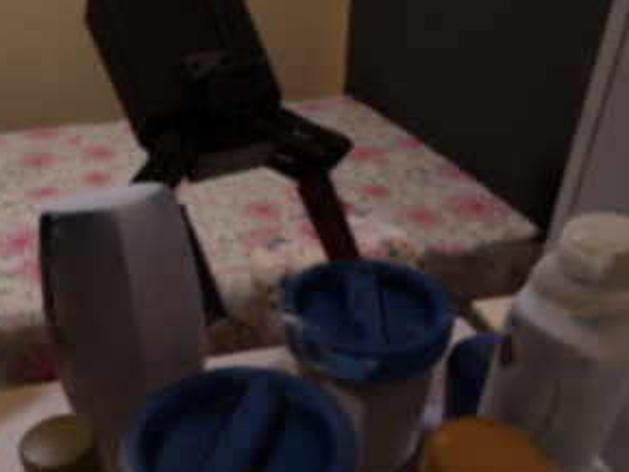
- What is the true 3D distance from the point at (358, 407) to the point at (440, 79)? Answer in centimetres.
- Approximately 184.1 cm.
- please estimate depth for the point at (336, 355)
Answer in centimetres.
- Approximately 27.8 cm.
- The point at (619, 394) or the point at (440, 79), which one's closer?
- The point at (619, 394).
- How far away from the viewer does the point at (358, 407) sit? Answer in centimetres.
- Approximately 29.7 cm.
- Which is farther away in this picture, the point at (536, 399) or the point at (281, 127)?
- The point at (281, 127).
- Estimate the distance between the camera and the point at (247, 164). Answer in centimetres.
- Approximately 38.8 cm.
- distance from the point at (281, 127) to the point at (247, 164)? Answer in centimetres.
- Approximately 3.0 cm.
